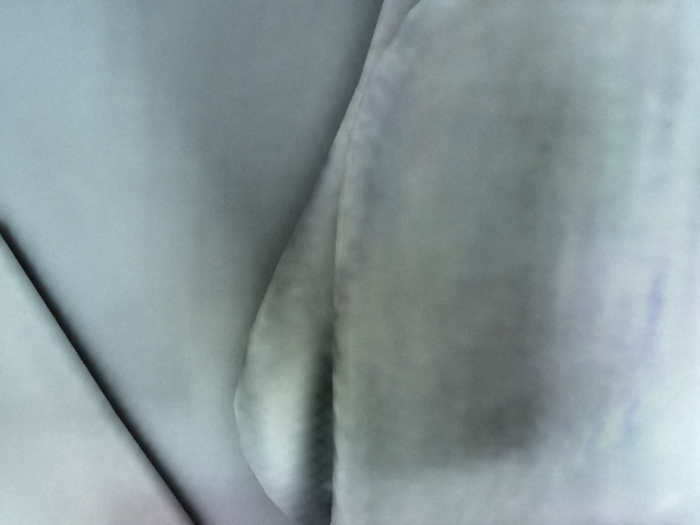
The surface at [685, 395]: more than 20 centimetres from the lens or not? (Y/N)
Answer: N.
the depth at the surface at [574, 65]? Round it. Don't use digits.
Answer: Nine centimetres.
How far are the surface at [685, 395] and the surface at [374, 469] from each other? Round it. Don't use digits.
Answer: Five centimetres.
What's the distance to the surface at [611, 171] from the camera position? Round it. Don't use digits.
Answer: Ten centimetres.
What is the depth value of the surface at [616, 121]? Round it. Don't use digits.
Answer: Ten centimetres.
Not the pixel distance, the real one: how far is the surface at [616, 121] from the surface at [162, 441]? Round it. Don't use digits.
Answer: Eight centimetres.
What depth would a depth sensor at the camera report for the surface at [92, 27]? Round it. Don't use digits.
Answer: Ten centimetres.
